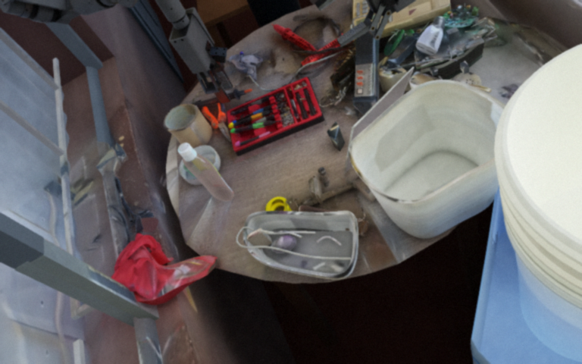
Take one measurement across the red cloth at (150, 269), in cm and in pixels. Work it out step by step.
Actual size ≈ 14.2 cm
Edge pixels: (116, 259), (191, 283)
Size in pixels = √((191 − 116)² + (283 − 259)²) = 79 px
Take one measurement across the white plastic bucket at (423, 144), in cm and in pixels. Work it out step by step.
Actual size ≈ 22.7 cm
Edge pixels: (400, 97), (483, 210)
Size in pixels = √((483 − 400)² + (210 − 97)²) = 140 px
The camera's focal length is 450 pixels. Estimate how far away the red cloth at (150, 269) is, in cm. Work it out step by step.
Depth = focal length × actual size / size in pixels = 450 × 14.2 / 79 = 80.9 cm
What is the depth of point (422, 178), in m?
0.81
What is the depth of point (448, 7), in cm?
91.5
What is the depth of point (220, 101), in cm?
106.9
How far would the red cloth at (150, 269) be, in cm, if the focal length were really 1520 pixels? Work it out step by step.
Depth = focal length × actual size / size in pixels = 1520 × 14.2 / 79 = 273.2 cm
